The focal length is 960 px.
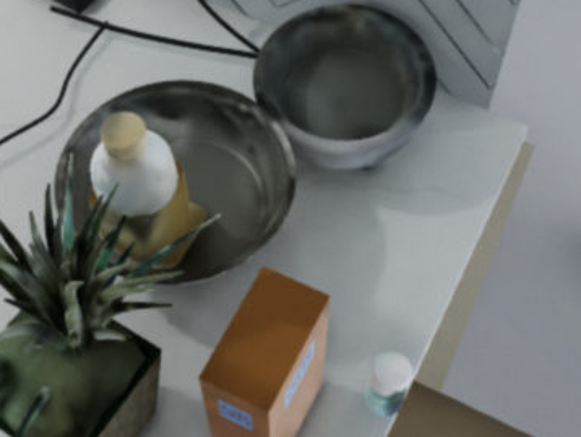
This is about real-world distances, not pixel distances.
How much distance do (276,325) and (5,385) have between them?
9.69 inches

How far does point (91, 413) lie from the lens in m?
0.838

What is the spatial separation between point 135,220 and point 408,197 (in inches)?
14.83

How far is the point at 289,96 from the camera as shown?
3.802ft

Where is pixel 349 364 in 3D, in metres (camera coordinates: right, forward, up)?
(0.064, 1.046, -0.159)

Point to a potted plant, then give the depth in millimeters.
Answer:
[107,377], 850 millimeters

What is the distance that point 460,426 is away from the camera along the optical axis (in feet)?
6.414

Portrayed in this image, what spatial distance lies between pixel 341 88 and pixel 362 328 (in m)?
0.302

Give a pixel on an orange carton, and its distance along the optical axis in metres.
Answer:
(276, 325), 0.836 metres

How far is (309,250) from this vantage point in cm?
111.8

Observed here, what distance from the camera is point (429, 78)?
1.111m

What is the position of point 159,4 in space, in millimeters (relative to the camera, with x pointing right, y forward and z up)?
(-181, 1317, 297)

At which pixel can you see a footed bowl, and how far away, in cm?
[377,95], 116.4 cm

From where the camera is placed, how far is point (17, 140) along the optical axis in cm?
119.8

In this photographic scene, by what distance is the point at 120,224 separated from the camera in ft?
2.992

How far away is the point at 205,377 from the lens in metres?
0.811
